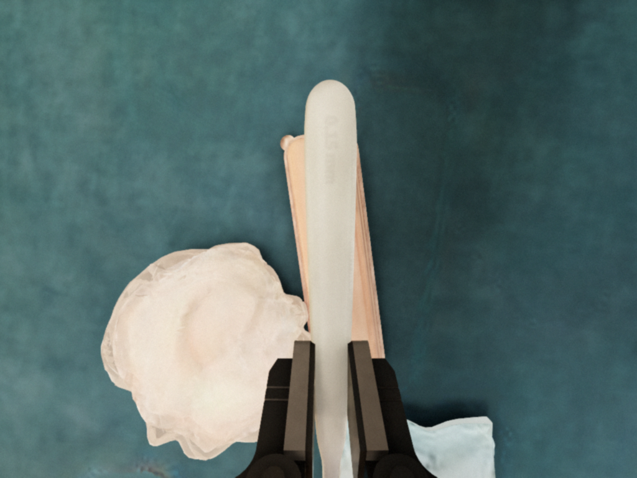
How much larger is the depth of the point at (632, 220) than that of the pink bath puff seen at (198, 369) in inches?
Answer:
1.4
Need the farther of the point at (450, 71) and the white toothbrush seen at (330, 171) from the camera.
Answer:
point at (450, 71)
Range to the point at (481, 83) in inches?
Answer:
9.2
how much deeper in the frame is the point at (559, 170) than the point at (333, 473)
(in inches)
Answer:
4.5
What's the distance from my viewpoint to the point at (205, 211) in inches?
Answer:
10.5
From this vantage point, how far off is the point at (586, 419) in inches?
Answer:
9.6
